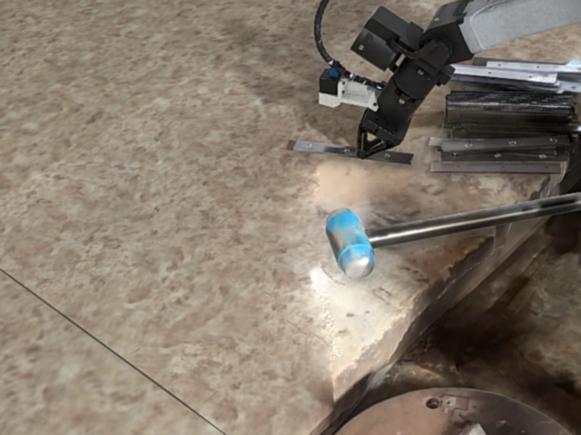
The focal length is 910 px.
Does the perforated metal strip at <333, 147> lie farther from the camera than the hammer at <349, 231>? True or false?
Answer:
True.
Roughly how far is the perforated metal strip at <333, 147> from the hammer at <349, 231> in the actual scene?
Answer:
Around 0.24 m, point to point.
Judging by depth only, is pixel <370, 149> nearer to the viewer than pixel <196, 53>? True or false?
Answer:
True.
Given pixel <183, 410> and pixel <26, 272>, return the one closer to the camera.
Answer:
That's pixel <183, 410>.
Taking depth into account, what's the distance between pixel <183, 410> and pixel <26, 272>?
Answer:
I get 0.36 m.
